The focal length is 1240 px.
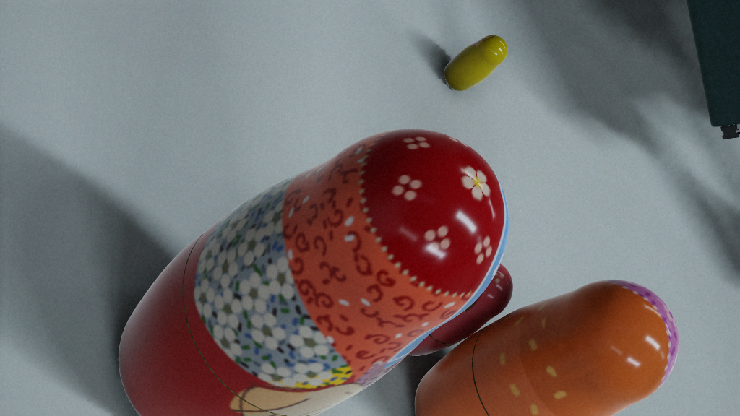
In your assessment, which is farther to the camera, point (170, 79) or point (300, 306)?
point (170, 79)

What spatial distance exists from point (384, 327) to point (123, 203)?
12.1cm

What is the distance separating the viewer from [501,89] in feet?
1.637

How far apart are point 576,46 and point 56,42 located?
0.830ft

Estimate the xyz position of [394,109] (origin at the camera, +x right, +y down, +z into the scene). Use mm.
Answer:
(9, -36, 454)

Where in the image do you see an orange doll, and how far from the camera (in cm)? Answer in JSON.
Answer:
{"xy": [617, 352], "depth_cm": 33.8}

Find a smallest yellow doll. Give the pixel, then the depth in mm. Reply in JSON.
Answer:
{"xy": [465, 74], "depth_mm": 470}

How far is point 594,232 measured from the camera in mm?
497

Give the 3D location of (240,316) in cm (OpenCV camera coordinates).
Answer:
(-3.0, 2.5, 28.6)

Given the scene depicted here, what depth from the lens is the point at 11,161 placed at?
34.7 centimetres

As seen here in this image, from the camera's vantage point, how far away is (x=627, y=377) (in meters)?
0.340

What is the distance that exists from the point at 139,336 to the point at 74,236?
44 mm

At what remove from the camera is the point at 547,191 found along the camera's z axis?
0.489 m

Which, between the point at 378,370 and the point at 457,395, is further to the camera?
the point at 457,395

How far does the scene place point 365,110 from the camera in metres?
0.445

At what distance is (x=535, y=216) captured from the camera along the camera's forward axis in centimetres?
47.8

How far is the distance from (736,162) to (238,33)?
0.276 metres

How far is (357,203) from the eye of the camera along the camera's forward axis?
263 millimetres
